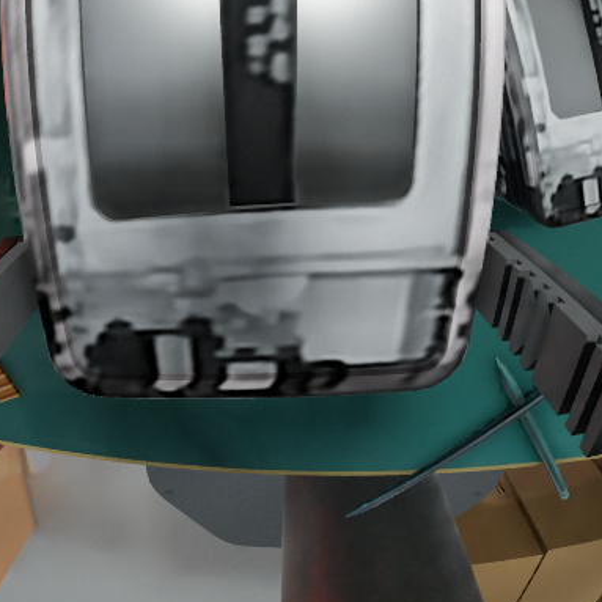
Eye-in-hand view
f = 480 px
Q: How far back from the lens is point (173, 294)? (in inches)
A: Looks like 3.0 inches.
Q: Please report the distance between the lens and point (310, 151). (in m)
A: It's roughly 0.069 meters from the lens.
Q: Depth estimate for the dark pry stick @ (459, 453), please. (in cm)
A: Its depth is about 22.6 centimeters.
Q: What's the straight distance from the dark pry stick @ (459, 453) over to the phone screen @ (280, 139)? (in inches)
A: ~8.1 inches
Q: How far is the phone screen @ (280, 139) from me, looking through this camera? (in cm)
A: It's roughly 6.7 centimeters from the lens.
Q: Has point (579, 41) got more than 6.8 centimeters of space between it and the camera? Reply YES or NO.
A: YES
